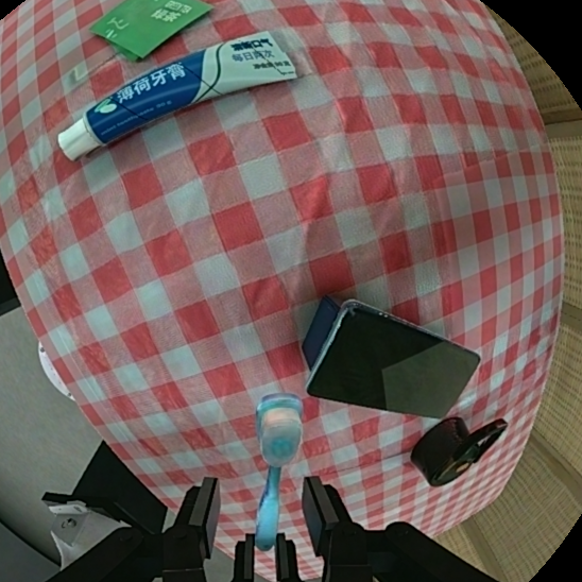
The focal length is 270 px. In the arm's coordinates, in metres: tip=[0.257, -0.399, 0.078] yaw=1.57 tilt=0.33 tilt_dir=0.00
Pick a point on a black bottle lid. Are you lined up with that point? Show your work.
Black bottle lid: at (450, 444)
Where the gripper would land: (257, 363)
Error right in the picture ≈ 0.238 m
Error up in the picture ≈ -0.110 m
Picture right, in the arm's axes = (cos(yaw), sin(yaw)) = (cos(1.57), sin(1.57)) = (0.001, 1.000)
Picture up, in the arm's axes = (-sin(yaw), cos(yaw)) = (-1.000, 0.001)
Move = error right × picture right + error up × picture up = 0.238 × (0.001, 1.000) + (-0.110) × (-1.000, 0.001) = (0.110, 0.238) m
Target = tip + move = (0.257, -0.399) + (0.110, 0.238) = (0.367, -0.161) m
Distance to move = √(0.110² + 0.238²) = 0.262 m
Lined up (within 0.02 m)? 0.262 ≥ 0.02, so no
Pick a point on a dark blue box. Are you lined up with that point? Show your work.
Dark blue box: at (317, 341)
Where the gripper would land: (257, 363)
Error right in the picture ≈ 0.044 m
Error up in the picture ≈ 0.034 m
Picture right, in the arm's axes = (cos(yaw), sin(yaw)) = (cos(1.57), sin(1.57)) = (0.001, 1.000)
Picture up, in the arm's axes = (-sin(yaw), cos(yaw)) = (-1.000, 0.001)
Move = error right × picture right + error up × picture up = 0.044 × (0.001, 1.000) + 0.034 × (-1.000, 0.001) = (-0.034, 0.044) m
Target = tip + move = (0.257, -0.399) + (-0.034, 0.044) = (0.223, -0.355) m
Distance to move = √((-0.034)² + 0.044²) = 0.056 m
Lined up (within 0.02 m)? 0.056 ≥ 0.02, so no
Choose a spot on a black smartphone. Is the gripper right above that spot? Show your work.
Black smartphone: at (408, 383)
Where the gripper would land: (257, 363)
Error right in the picture ≈ 0.120 m
Error up in the picture ≈ 0.005 m (measured in the arm's xy plane; from this camera angle, the point appears below the landing spot)
Picture right, in the arm's axes = (cos(yaw), sin(yaw)) = (cos(1.57), sin(1.57)) = (0.001, 1.000)
Picture up, in the arm's axes = (-sin(yaw), cos(yaw)) = (-1.000, 0.001)
Move = error right × picture right + error up × picture up = 0.120 × (0.001, 1.000) + 0.005 × (-1.000, 0.001) = (-0.005, 0.120) m
Target = tip + move = (0.257, -0.399) + (-0.005, 0.120) = (0.252, -0.279) m
Distance to move = √((-0.005)² + 0.120²) = 0.120 m
Lined up (within 0.02 m)? 0.120 ≥ 0.02, so no
